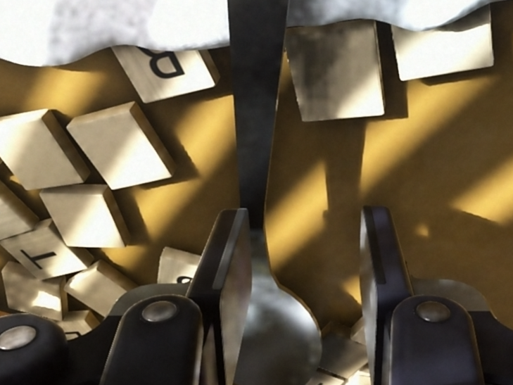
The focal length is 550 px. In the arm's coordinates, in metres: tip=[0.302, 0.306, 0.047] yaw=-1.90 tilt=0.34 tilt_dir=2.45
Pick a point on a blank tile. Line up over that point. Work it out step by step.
Blank tile: at (34, 154)
Where the gripper would land: (314, 199)
Error right in the image ≈ -0.069 m
Error up in the image ≈ 0.012 m
Image right, in the arm's axes = (cos(yaw), sin(yaw)) = (cos(-1.90), sin(-1.90)) = (-0.323, -0.946)
Image up, in the arm's axes = (-sin(yaw), cos(yaw)) = (0.946, -0.323)
Move = error right × image right + error up × image up = -0.069 × (-0.323, -0.946) + 0.012 × (0.946, -0.323) = (0.034, 0.061) m
Goal = tip + move = (0.302, 0.306) + (0.034, 0.061) = (0.336, 0.367) m
Length of the move = √(0.034² + 0.061²) = 0.070 m
Lined up before the move (within 0.02 m)? 0.070 ≥ 0.02, so no
